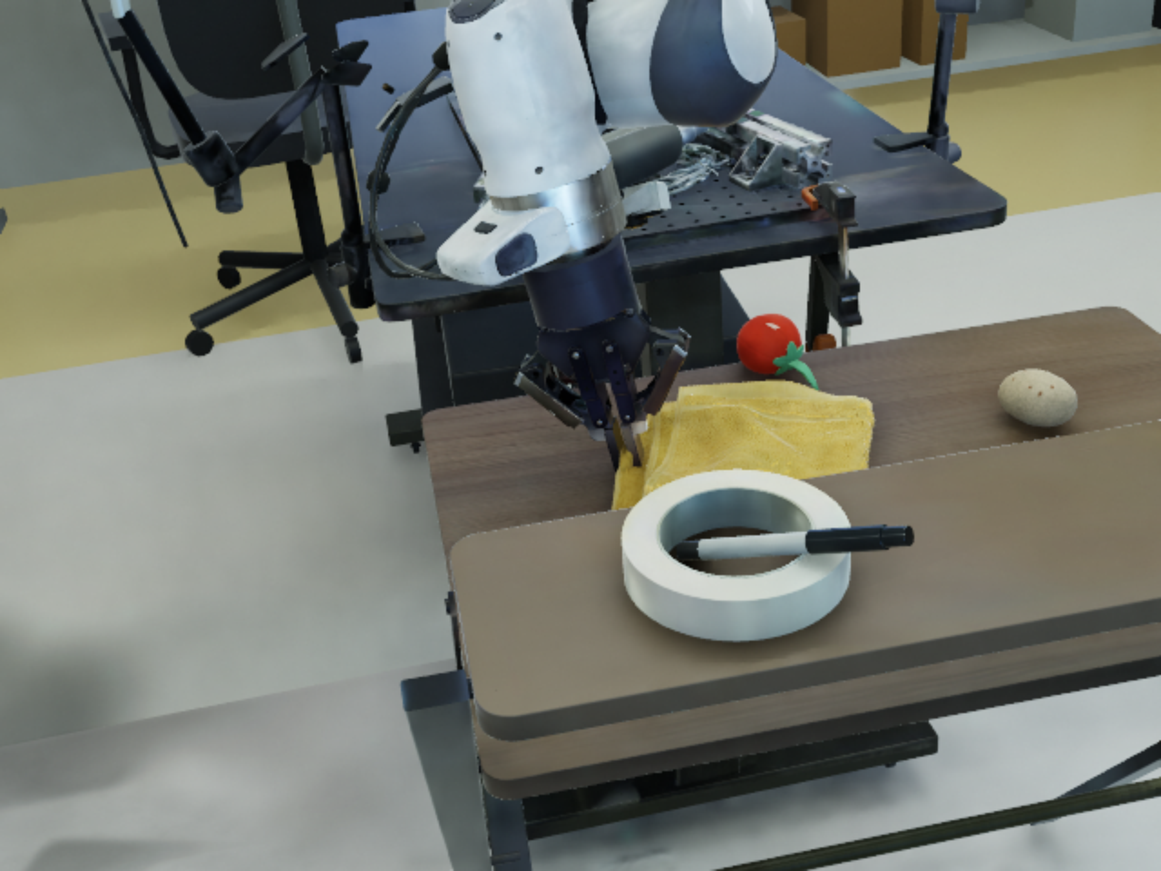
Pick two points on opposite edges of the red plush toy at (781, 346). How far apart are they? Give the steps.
True span ≈ 4.7 cm
Edge pixels: (774, 373), (790, 319)
Apparent span = √((790 - 774)² + (373 - 319)²) = 56 px
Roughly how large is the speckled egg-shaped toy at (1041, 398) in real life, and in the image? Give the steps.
True span ≈ 5.6 cm
Edge pixels: (1000, 398), (1077, 398)
Apparent span = 1077 - 1000 = 77 px
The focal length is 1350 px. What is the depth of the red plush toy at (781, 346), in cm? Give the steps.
Distance from the camera = focal length × true span / apparent span = 1350 × 4.7 / 56 = 113.3 cm
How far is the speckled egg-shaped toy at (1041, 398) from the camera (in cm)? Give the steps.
Distance from the camera = focal length × true span / apparent span = 1350 × 5.6 / 77 = 98.2 cm
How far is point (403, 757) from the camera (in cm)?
180.0
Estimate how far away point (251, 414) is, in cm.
268.9
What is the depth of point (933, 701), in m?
0.780
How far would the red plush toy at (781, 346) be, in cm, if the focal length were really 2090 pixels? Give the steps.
Distance from the camera = focal length × true span / apparent span = 2090 × 4.7 / 56 = 175.4 cm
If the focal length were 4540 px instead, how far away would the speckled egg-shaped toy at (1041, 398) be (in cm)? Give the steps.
Distance from the camera = focal length × true span / apparent span = 4540 × 5.6 / 77 = 330.2 cm
